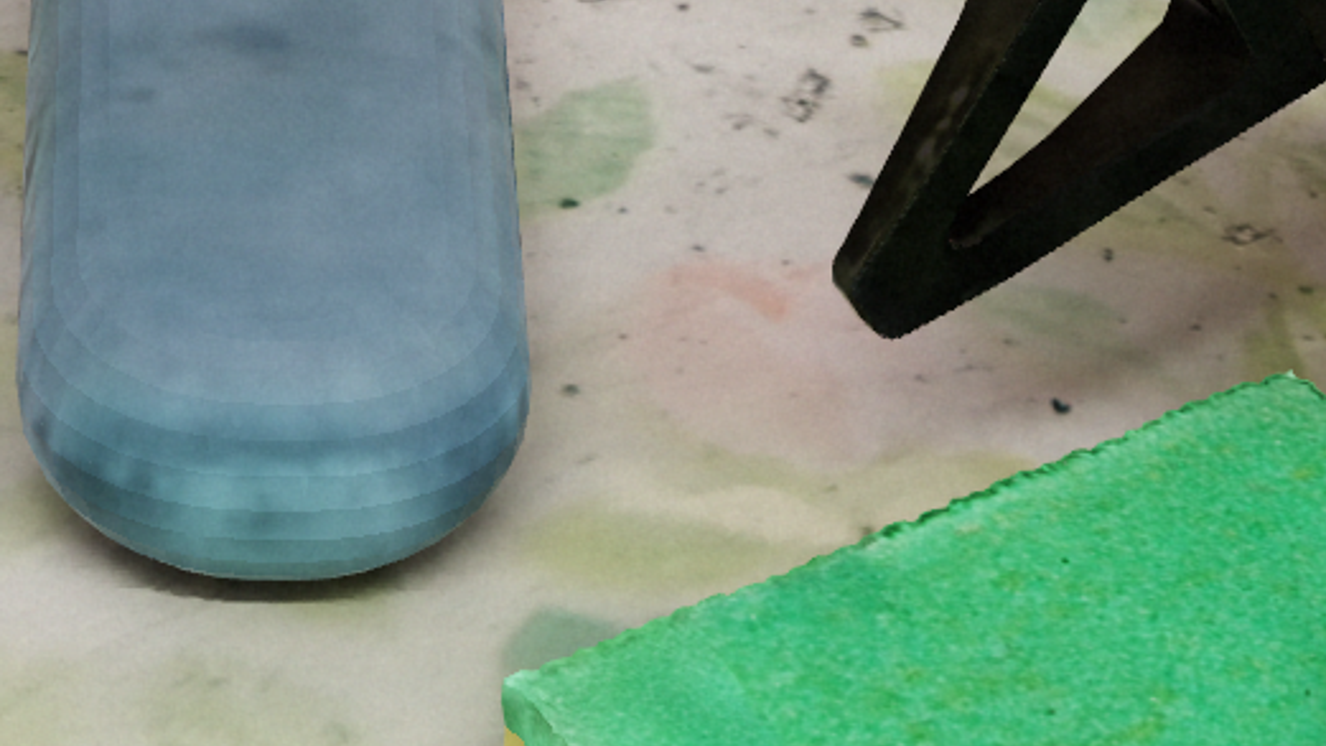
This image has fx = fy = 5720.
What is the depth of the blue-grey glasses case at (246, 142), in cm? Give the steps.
Actual size ≈ 6.0 cm
Opposite edges: (23, 142), (513, 142)
Apparent size = 513 − 23 = 490 px
Depth = focal length × actual size ÷ apparent size = 5720 × 6.0 ÷ 490 = 70.0 cm
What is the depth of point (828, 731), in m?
0.64
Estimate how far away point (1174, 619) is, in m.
0.66
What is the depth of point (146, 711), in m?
0.66
